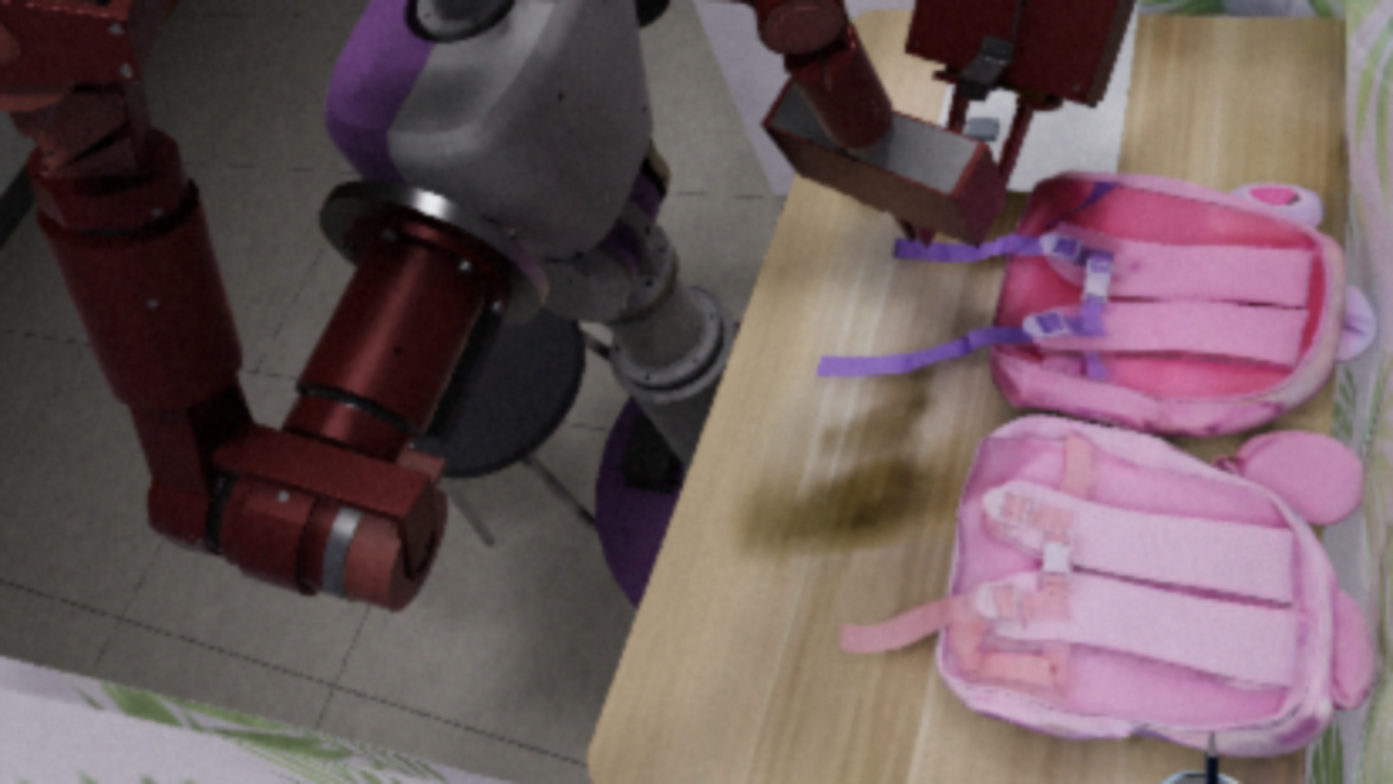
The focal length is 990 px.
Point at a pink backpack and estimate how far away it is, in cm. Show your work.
Location: (1105, 593)
Edges: (1142, 736), (1187, 454)
Size in pixels = √((1187 - 1142)² + (736 - 454)²) = 286 px
Actual size ≈ 24.9 cm
Depth = focal length · actual size / size in pixels = 990 · 24.9 / 286 = 86.2 cm
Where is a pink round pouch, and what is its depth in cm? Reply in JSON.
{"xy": [1320, 489], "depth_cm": 86.2}
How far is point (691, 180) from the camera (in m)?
2.29
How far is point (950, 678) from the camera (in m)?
0.84
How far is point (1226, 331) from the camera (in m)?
0.92
